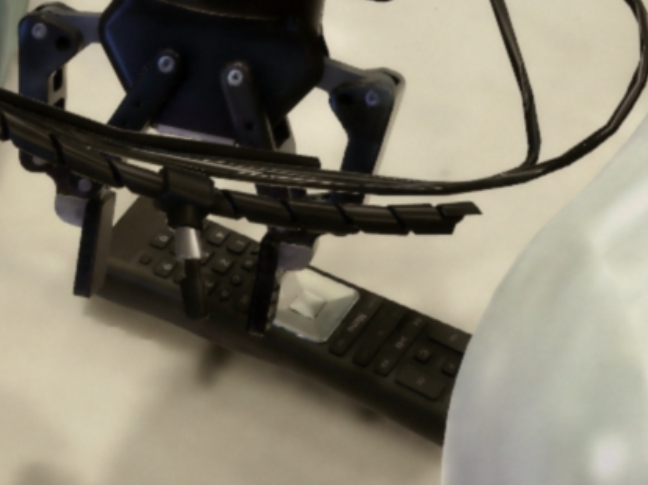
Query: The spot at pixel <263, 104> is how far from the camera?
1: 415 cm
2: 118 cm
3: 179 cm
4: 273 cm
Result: 2
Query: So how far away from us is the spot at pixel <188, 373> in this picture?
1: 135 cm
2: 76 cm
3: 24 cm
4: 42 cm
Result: 1
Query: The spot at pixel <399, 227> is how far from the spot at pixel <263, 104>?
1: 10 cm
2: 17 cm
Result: 2
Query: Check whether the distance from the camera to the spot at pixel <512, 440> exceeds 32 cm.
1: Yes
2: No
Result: 1
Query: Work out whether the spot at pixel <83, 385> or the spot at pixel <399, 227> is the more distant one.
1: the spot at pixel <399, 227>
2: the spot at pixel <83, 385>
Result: 2
